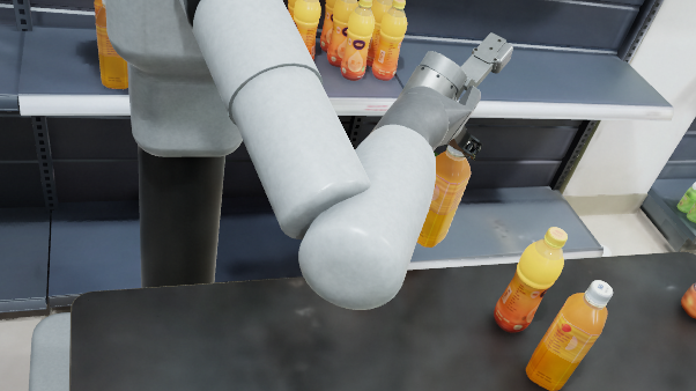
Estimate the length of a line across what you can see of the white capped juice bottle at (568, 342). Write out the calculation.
Actual size ≈ 6.3 cm
Endpoints: (548, 329), (585, 353)
Size in the image = √((585 - 548)² + (353 - 329)²) = 44 px
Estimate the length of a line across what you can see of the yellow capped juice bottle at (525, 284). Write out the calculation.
Actual size ≈ 5.3 cm
Endpoints: (513, 278), (543, 294)
Size in the image = √((543 - 513)² + (294 - 278)²) = 34 px
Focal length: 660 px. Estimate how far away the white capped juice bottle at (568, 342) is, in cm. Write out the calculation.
Distance from the camera = focal length · actual size / size in the image = 660 · 6.3 / 44 = 94.5 cm
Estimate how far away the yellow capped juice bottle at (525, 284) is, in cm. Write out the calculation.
Distance from the camera = focal length · actual size / size in the image = 660 · 5.3 / 34 = 102.9 cm
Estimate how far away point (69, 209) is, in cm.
195.2
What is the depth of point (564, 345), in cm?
96.4
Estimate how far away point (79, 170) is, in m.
1.905
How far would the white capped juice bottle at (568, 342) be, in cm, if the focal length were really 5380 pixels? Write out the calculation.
Distance from the camera = focal length · actual size / size in the image = 5380 · 6.3 / 44 = 770.3 cm
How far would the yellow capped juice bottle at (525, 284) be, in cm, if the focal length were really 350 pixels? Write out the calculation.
Distance from the camera = focal length · actual size / size in the image = 350 · 5.3 / 34 = 54.6 cm
